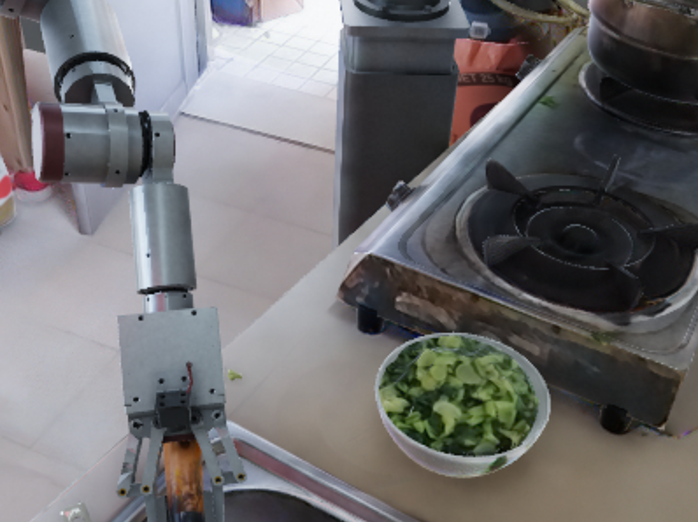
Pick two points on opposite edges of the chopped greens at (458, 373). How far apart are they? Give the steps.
Actual span ≈ 4.8 cm
Edges: (438, 363), (485, 386)
Span in pixels = √((485 − 438)² + (386 − 363)²) = 52 px
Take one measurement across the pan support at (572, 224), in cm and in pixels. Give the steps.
Actual span ≈ 23.7 cm
Edges: (482, 193), (695, 267)
Span in pixels = √((695 − 482)² + (267 − 193)²) = 225 px
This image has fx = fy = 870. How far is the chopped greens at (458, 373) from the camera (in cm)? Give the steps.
Depth = focal length × actual span / span in pixels = 870 × 4.8 / 52 = 80.3 cm
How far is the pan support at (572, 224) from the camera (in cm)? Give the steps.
Depth = focal length × actual span / span in pixels = 870 × 23.7 / 225 = 91.6 cm
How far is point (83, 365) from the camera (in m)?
1.81
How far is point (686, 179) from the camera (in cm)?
103.6
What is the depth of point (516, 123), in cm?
111.5
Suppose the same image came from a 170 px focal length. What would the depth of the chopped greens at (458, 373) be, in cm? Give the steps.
Depth = focal length × actual span / span in pixels = 170 × 4.8 / 52 = 15.7 cm
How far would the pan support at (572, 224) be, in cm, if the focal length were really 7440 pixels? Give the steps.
Depth = focal length × actual span / span in pixels = 7440 × 23.7 / 225 = 783.7 cm
